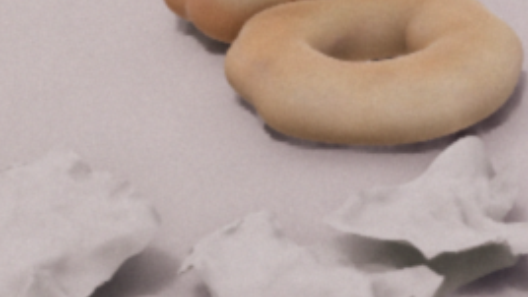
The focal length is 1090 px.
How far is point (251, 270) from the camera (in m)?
0.295
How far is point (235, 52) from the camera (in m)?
0.393
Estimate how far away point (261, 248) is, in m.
0.302
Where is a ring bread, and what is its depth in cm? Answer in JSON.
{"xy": [312, 93], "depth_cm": 36.2}
